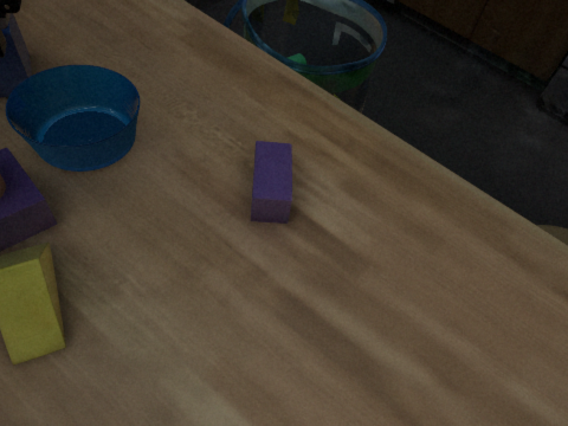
Taking depth into account, the purple block @ (279, 165) and the yellow triangle @ (38, 328) are 25 centimeters apart.
The blue bowl @ (82, 122) and the point at (224, 382) are 32 centimeters apart.
The blue bowl @ (82, 122) appears at a camera distance of 52 centimeters.
The point at (296, 307) lies at a distance from the point at (37, 232) of about 24 centimeters.
Between the purple block @ (279, 165) and the yellow triangle @ (38, 328), the one closer to the camera is the yellow triangle.
The camera sees the point at (224, 382) at a depth of 37 centimeters.
